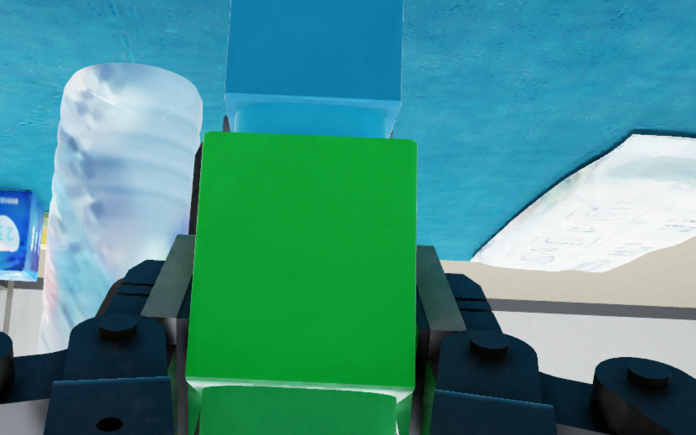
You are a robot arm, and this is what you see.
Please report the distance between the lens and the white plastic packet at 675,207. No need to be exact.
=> 0.54m
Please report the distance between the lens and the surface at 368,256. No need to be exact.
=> 0.12m
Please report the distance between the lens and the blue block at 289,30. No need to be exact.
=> 0.16m
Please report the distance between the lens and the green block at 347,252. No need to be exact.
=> 0.12m
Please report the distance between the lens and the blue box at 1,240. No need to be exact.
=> 0.60m
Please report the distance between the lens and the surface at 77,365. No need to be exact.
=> 0.10m
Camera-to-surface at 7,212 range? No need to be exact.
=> 0.60m
